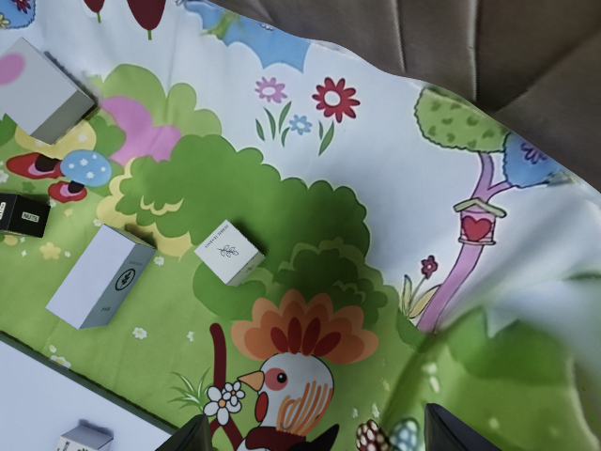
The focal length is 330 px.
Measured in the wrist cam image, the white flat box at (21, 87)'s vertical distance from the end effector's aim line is thirteen centimetres up.
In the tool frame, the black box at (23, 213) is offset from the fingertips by twenty-six centimetres left, two centimetres up and twenty-two centimetres forward.
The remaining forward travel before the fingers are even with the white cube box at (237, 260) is eighteen centimetres.
